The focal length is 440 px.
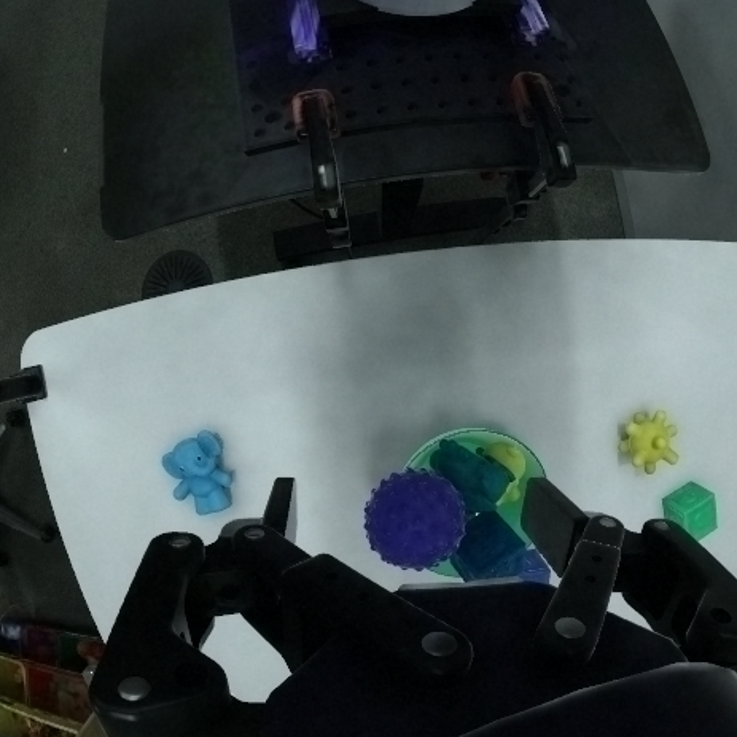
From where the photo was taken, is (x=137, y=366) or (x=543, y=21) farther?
(x=137, y=366)

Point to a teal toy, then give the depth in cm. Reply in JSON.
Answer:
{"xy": [486, 475], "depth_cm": 34.9}

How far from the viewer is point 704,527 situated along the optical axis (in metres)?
0.413

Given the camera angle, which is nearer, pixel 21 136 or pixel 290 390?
pixel 290 390

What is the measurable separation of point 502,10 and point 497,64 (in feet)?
0.172

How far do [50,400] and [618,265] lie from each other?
71.9 cm

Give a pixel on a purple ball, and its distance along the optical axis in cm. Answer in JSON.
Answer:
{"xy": [427, 522], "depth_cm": 30.3}

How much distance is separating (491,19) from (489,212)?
2.153ft

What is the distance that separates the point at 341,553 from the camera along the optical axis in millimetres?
476

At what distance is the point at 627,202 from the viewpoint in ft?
3.323

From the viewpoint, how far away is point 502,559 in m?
0.337

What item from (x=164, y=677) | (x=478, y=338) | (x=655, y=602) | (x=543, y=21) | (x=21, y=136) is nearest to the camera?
(x=164, y=677)

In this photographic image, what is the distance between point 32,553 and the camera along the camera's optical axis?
3.848ft

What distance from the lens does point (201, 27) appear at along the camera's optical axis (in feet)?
1.066

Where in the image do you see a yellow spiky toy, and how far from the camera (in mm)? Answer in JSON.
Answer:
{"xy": [645, 440], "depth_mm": 409}

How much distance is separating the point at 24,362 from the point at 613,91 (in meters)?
0.756

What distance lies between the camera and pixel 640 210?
3.162 ft

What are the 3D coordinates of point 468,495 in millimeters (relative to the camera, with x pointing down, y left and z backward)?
(106, -85, -352)

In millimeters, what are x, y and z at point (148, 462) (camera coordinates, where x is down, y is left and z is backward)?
(110, 263, -472)

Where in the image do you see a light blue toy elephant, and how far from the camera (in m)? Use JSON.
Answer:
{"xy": [209, 497], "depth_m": 0.447}

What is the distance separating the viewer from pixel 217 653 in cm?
49.5
